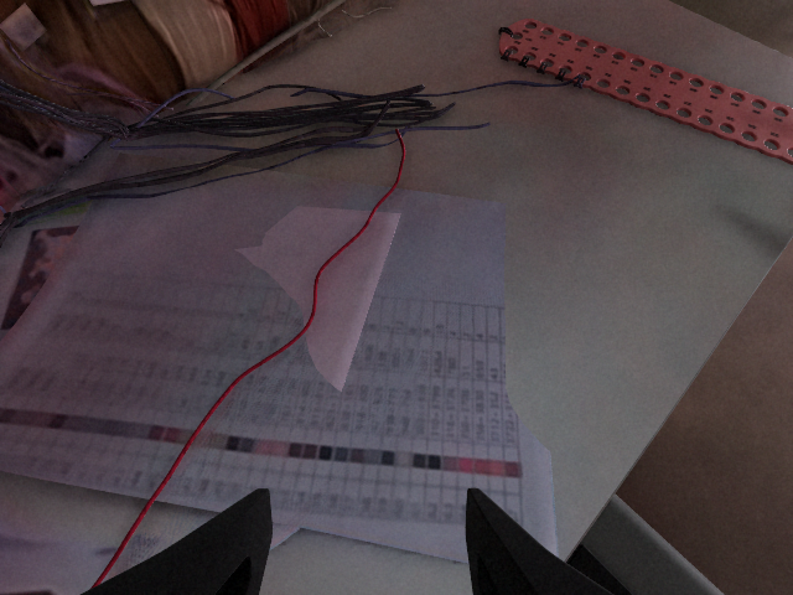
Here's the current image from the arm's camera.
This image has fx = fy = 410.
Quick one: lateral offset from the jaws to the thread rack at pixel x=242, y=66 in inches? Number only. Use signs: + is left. 4.4
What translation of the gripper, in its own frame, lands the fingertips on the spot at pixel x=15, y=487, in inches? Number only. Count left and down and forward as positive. [6.9, 2.3, 3.2]
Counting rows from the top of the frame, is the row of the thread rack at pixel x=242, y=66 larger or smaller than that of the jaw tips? smaller
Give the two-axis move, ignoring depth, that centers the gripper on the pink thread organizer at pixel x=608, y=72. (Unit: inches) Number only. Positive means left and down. [-7.0, -6.9]
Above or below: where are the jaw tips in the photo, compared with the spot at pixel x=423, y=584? above
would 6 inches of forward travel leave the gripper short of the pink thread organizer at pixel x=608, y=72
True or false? true
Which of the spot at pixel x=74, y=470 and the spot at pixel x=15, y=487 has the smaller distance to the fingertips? spot at pixel x=74, y=470
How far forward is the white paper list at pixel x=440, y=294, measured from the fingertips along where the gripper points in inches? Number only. 5.9
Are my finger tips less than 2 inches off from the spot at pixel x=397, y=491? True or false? false
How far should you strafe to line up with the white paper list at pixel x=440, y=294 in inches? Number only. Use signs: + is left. -1.3
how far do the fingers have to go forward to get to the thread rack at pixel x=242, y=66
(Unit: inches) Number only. 10.3
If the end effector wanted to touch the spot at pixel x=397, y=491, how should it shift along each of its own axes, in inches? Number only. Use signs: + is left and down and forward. [-0.3, 2.4, 3.2]
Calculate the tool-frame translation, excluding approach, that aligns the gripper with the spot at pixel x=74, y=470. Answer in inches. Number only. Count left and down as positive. [5.5, 1.7]
